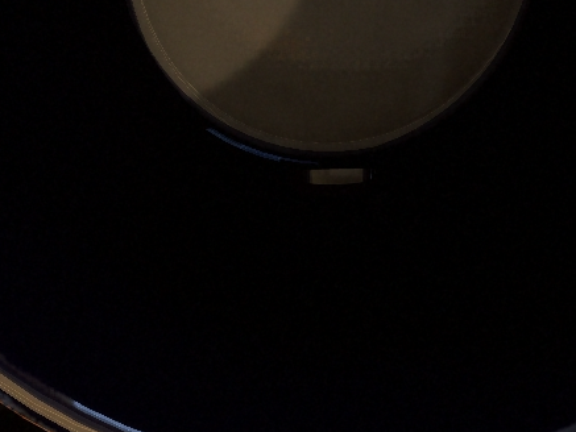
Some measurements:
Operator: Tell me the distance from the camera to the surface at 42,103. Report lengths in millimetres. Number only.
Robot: 108
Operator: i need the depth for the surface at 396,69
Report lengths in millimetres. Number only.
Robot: 155
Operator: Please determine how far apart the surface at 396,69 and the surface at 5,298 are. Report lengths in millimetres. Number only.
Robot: 92
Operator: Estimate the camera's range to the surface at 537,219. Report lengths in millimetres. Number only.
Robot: 107
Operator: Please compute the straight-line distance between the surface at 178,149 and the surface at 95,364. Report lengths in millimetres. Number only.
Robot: 66
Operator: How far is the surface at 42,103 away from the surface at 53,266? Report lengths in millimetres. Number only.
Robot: 27
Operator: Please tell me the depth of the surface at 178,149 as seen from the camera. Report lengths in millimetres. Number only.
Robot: 143
